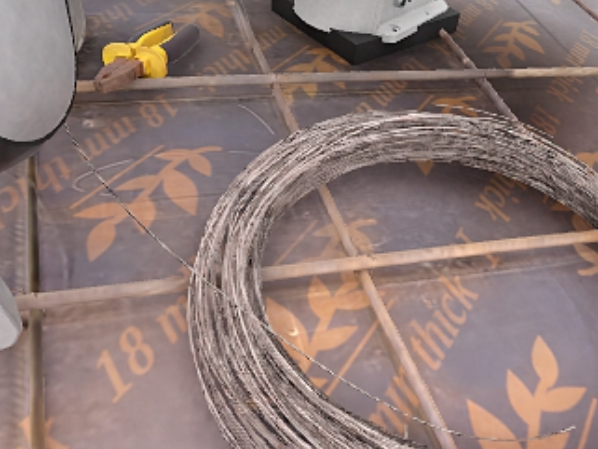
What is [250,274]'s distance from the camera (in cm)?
42.8

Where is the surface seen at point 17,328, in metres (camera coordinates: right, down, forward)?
(-0.158, 0.064, 0.338)

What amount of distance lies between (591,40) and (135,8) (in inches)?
26.09

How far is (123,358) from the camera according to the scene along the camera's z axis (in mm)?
407

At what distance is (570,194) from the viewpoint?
1.714 feet

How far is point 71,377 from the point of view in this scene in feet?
1.293

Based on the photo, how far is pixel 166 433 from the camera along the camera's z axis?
365 mm

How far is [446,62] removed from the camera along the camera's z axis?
76.3 cm

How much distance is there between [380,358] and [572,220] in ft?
0.906

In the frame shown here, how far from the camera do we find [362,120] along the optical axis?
54.5 centimetres

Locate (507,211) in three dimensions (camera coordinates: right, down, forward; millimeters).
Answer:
(216, -10, 548)

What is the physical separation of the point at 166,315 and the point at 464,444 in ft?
0.797

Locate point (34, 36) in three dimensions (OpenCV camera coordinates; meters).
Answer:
(-0.095, -0.066, 0.232)

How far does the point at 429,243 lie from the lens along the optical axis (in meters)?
0.509

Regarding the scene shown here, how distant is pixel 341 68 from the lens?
2.397 feet
